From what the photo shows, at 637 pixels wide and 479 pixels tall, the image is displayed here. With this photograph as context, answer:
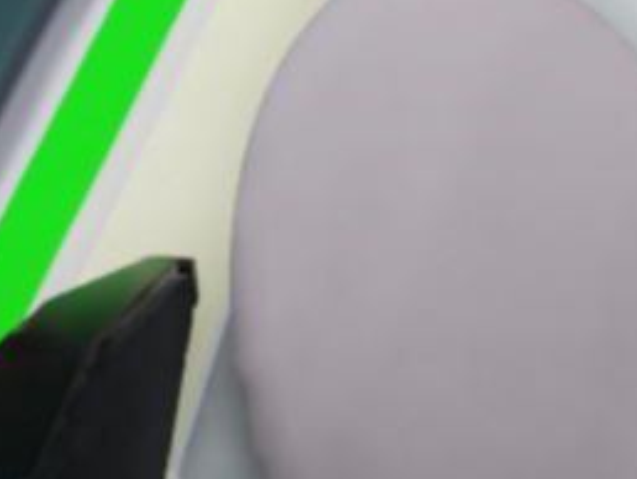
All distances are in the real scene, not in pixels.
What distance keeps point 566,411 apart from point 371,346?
19 mm

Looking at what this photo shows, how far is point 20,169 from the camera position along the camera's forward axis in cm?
13.7

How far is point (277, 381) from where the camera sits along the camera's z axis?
0.322ft

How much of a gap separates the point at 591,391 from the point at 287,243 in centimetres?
3.1

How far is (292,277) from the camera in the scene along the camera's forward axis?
0.326 feet

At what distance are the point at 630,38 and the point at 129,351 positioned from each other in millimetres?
59

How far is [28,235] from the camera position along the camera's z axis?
13.5 centimetres

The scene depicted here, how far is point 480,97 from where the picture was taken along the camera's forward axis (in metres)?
0.099

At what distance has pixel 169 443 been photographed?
101 millimetres

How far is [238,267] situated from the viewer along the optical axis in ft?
0.332

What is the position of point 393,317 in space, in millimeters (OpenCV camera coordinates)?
(7, 7, 97)

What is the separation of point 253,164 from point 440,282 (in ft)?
0.070

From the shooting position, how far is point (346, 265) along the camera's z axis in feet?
0.324

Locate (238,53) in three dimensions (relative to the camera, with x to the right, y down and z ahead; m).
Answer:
(-0.010, -0.023, 0.135)

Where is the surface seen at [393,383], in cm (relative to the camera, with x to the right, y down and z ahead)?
(0.7, 1.3, 9.7)

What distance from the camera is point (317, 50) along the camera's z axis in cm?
10.3
